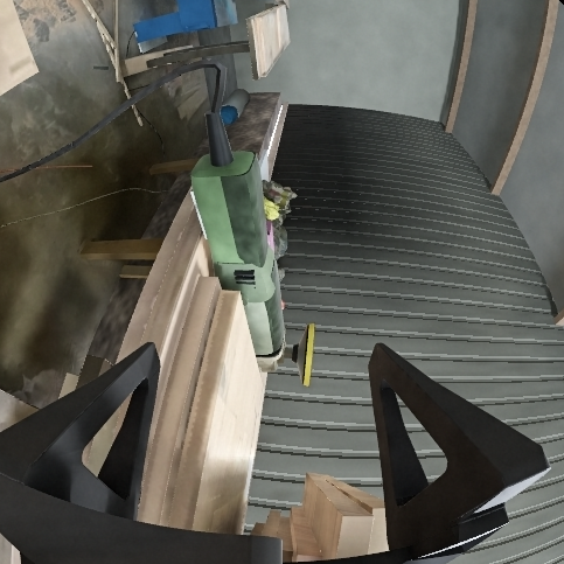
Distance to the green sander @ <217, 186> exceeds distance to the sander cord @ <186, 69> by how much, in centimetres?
about 5.2 centimeters
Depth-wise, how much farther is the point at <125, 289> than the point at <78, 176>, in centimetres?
about 38.0 centimeters
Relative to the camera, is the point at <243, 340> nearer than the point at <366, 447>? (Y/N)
Y
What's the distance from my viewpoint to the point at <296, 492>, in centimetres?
about 100.8 centimeters
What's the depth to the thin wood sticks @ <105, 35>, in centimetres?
about 93.1 centimeters
